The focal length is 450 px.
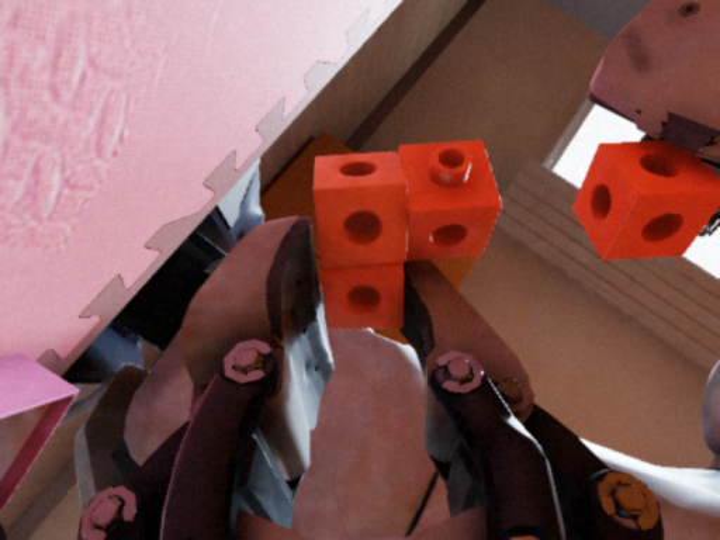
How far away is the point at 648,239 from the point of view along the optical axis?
0.10m

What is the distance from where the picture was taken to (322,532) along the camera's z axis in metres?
0.27

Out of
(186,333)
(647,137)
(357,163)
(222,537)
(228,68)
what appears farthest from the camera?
(228,68)

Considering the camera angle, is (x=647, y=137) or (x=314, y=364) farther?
(x=647, y=137)

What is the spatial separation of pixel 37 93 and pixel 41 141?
0.02 metres

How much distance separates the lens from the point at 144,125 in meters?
0.19

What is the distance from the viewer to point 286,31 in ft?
0.77

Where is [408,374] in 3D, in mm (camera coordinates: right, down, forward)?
(34, 73, 311)

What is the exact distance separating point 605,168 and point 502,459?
2.88 inches

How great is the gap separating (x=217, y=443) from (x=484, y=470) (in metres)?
0.04

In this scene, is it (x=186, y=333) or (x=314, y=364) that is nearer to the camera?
(x=186, y=333)

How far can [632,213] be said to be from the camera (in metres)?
0.10

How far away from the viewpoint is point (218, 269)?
8.8cm

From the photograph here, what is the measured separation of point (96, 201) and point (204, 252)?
0.48m

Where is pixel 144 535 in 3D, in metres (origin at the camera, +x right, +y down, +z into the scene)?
(-0.035, 0.043, 0.073)

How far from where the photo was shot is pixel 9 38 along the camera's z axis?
4.79 inches

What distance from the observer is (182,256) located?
653mm
